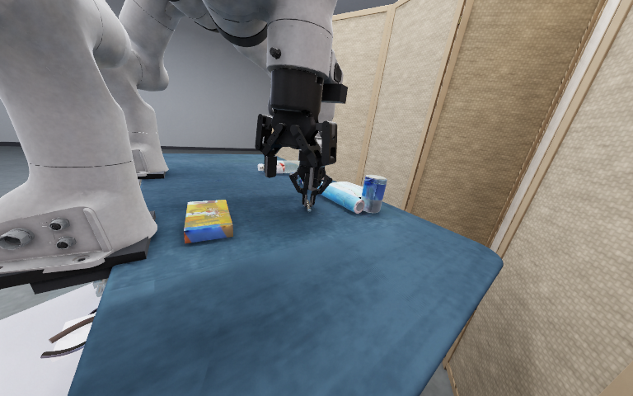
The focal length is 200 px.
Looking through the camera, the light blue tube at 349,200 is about 24.4 in away.
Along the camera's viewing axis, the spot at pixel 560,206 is 21.2 in out.
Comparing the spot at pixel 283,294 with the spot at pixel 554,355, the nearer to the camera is the spot at pixel 283,294.
